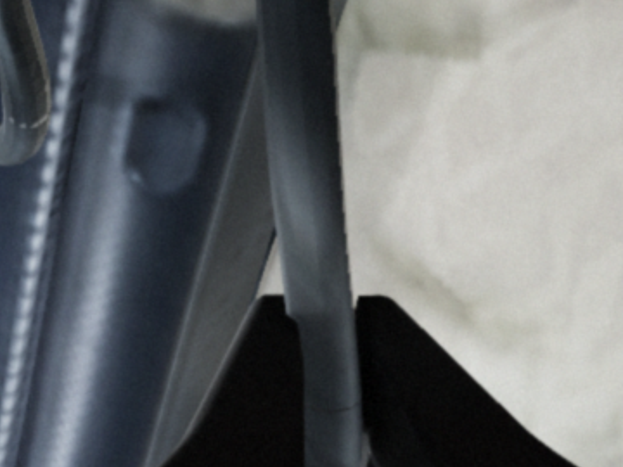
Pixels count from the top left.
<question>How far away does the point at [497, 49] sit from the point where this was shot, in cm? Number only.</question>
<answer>23.0</answer>
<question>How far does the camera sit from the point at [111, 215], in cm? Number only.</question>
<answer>22.1</answer>
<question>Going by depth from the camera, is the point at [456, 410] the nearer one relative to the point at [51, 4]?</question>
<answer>yes</answer>
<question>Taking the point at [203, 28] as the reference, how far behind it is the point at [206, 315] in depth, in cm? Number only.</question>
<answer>4.9</answer>
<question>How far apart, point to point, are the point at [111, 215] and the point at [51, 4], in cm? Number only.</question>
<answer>3.8</answer>
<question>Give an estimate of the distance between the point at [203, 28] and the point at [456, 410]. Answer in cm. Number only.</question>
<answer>12.3</answer>
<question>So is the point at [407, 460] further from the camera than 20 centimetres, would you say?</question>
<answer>no</answer>
